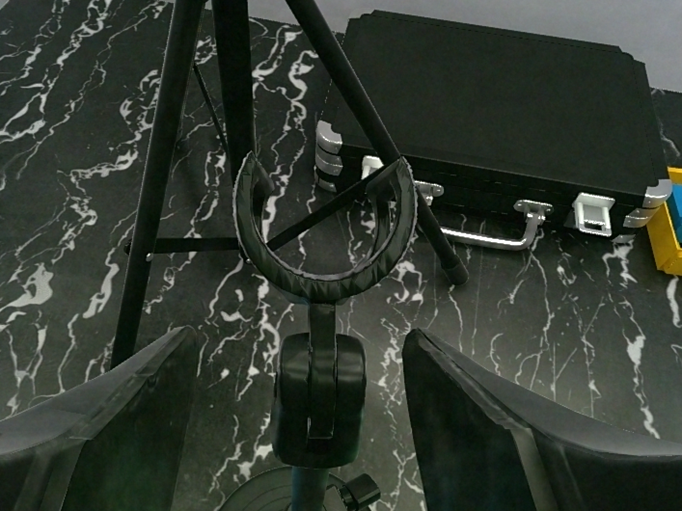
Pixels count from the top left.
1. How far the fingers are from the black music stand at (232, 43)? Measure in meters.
0.205 meters
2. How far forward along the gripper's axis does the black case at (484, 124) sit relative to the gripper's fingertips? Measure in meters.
0.342 meters
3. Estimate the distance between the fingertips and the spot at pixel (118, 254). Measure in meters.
0.390 meters
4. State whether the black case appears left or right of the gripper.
right
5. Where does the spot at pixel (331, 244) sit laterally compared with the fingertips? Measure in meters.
0.023 meters right
